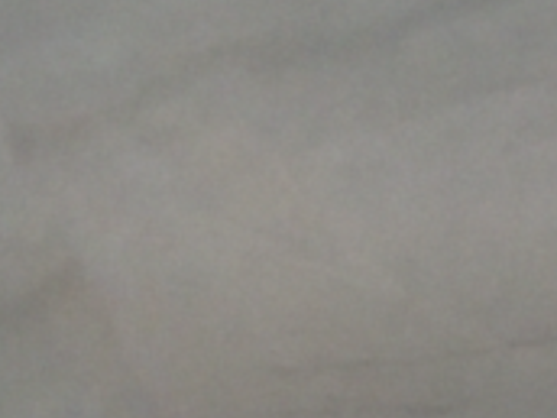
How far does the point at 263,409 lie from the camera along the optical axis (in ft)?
0.555

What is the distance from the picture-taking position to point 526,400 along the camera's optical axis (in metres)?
0.164

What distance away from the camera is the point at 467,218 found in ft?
0.591

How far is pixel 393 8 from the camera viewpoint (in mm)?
203

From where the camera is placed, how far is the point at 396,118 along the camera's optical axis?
0.191m

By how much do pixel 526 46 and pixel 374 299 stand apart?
40mm

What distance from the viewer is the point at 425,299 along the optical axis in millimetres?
174

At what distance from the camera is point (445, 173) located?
0.185m

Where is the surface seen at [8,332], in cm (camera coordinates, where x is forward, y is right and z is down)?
(18.1, -2.9, 1.3)

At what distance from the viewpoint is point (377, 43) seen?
19.9 cm

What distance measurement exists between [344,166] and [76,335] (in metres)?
0.036

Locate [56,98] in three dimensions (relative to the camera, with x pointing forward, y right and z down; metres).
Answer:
(0.203, -0.027, -0.013)

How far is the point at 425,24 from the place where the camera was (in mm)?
200

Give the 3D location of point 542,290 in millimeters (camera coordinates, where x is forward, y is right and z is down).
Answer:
(172, 28, 9)
